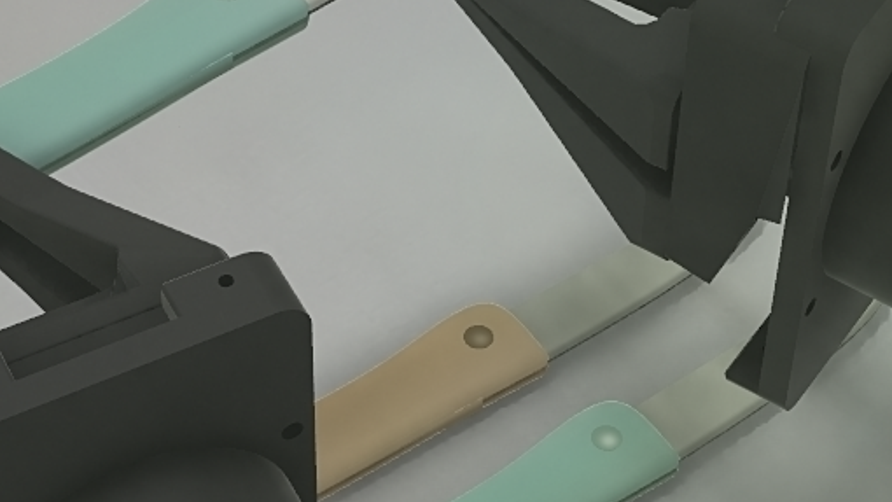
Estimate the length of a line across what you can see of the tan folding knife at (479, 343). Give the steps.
True size ≈ 2.2 cm
Endpoints: (460, 309), (507, 393)
Size in pixels = √((507 − 460)² + (393 − 309)²) = 96 px
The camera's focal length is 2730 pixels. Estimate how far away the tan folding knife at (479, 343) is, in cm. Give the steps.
Depth = focal length × true size / size in pixels = 2730 × 2.2 / 96 = 62.6 cm
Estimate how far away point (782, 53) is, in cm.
44.9
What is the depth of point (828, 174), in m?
0.465
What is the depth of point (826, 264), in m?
0.488
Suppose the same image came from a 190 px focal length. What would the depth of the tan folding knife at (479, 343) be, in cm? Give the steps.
Depth = focal length × true size / size in pixels = 190 × 2.2 / 96 = 4.4 cm
